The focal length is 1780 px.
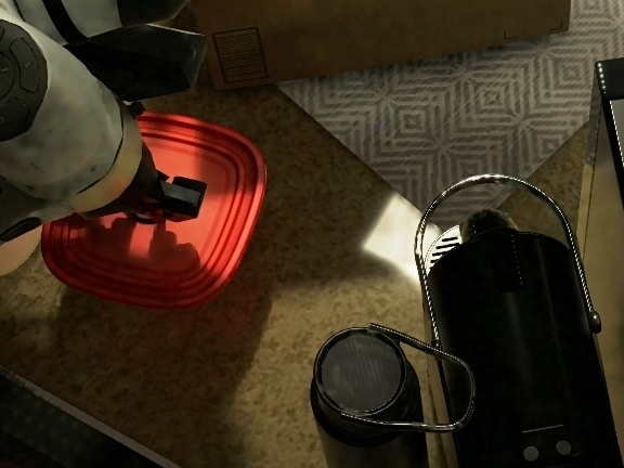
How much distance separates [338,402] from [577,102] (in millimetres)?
464

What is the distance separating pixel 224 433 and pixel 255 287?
126 mm

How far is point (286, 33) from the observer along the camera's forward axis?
1453 millimetres

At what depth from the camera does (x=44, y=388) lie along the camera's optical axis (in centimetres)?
143.1

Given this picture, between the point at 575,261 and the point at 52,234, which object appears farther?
the point at 52,234

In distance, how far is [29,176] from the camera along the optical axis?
1099 mm

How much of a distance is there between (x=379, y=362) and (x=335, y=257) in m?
0.31

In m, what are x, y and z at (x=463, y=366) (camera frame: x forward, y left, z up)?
(1.139, -0.097, -0.085)

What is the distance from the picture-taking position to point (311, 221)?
4.827 feet

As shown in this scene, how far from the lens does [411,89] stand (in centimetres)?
151.2

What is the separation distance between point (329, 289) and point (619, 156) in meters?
0.36

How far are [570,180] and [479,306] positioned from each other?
315mm

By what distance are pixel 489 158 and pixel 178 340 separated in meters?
0.30

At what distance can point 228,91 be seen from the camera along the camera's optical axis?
153.1 cm

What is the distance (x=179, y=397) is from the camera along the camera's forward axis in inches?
55.77

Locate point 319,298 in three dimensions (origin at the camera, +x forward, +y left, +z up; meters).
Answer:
(1.441, -0.006, -0.052)

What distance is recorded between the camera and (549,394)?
114.8 cm

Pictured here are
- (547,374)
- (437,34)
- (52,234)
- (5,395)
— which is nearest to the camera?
(547,374)

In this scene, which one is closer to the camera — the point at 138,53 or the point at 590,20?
the point at 138,53

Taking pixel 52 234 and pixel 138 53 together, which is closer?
pixel 138 53

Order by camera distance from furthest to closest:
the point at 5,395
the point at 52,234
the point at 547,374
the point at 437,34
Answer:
the point at 5,395, the point at 437,34, the point at 52,234, the point at 547,374

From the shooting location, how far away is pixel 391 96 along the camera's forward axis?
1.51m

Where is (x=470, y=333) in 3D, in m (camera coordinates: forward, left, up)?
(1.181, -0.106, -0.066)
